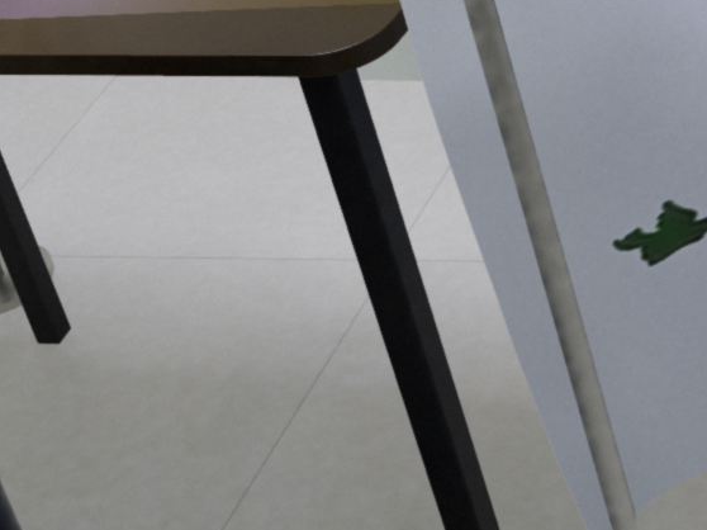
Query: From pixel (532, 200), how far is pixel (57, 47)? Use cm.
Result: 41 centimeters
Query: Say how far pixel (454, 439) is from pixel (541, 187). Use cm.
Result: 35 centimeters
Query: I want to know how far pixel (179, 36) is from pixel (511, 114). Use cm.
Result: 31 centimeters
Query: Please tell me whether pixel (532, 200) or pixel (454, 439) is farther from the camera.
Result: pixel (454, 439)
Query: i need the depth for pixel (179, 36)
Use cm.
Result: 183 centimeters
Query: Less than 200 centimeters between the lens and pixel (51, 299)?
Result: no
